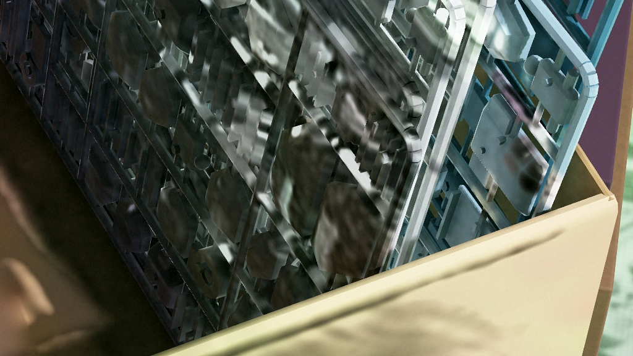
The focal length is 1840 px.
Could you check if the gray plastic runners at [382, 135] is closer to the camera than 20 inches?
Yes.
Could you check if the spot at [28, 20] is closer to the camera than 53 inches?
Yes.
Could you check if the parts runner at [597, 38] is closer to the camera than 30 inches?
Yes.
